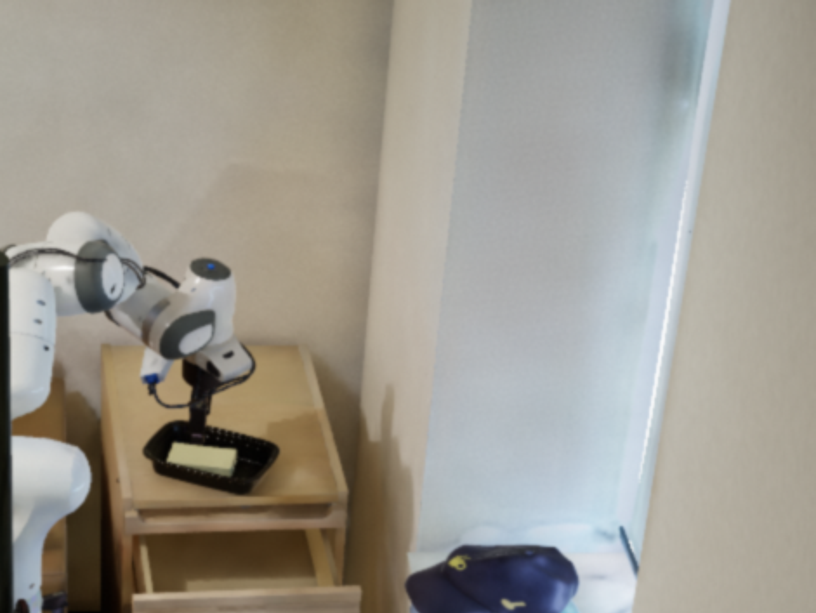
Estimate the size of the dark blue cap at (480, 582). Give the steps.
Real size ~ 27.3 cm
Edges: (404, 586), (577, 579)
Size in the image = sqrt((577 - 404)**2 + (586 - 579)**2) = 173 px
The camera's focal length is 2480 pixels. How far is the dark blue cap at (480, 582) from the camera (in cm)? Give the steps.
Distance from the camera = focal length * real size / size in the image = 2480 * 27.3 / 173 = 391.4 cm
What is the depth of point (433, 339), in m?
3.932
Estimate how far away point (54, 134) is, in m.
4.497
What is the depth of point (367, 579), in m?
4.730
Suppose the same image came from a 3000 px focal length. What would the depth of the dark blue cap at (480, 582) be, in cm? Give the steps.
Distance from the camera = focal length * real size / size in the image = 3000 * 27.3 / 173 = 473.4 cm
